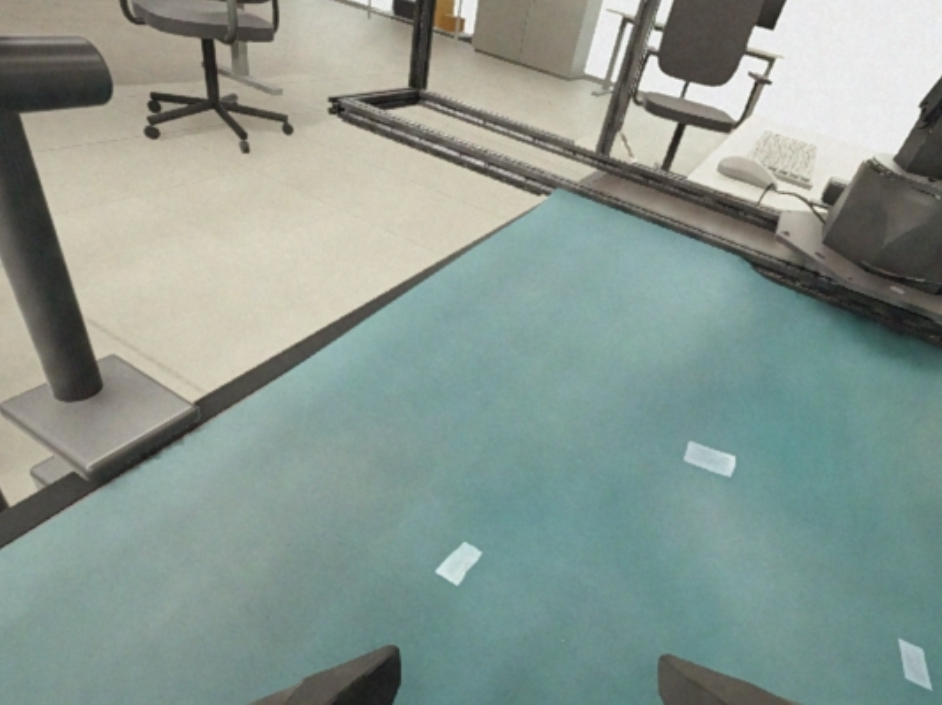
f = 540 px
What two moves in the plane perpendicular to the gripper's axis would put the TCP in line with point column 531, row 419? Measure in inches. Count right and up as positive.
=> [0.3, 1.1]
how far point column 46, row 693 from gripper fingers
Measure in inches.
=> 5.5
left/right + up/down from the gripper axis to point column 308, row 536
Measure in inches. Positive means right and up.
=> [-3.3, 0.1]
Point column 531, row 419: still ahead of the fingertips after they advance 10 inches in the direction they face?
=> no
